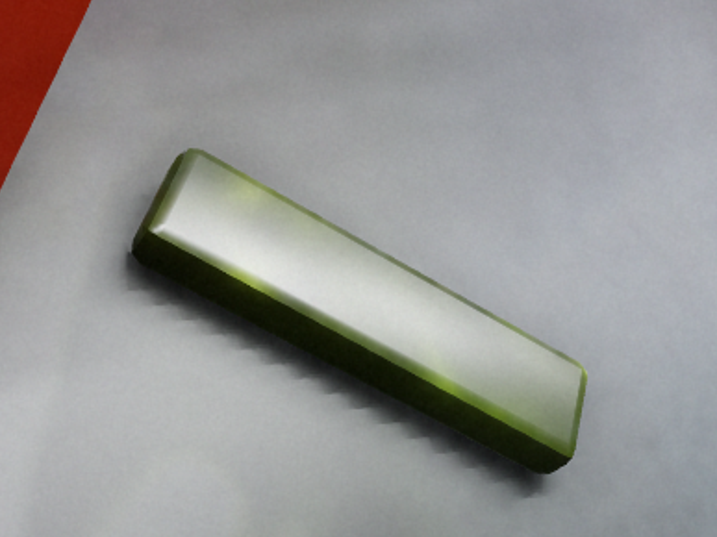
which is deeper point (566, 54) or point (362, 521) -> Point (566, 54) is more distant.
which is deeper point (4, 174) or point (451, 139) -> Point (451, 139) is more distant.
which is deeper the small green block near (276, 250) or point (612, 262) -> Point (612, 262) is more distant.
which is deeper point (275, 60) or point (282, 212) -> Point (275, 60) is more distant.
